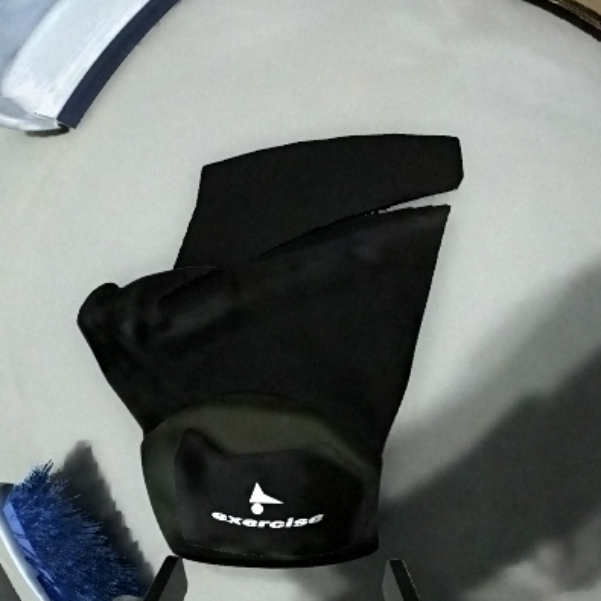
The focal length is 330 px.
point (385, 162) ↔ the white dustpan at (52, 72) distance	24 centimeters
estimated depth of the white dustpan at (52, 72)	15 centimeters
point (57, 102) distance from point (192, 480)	22 centimeters
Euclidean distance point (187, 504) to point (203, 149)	14 centimeters
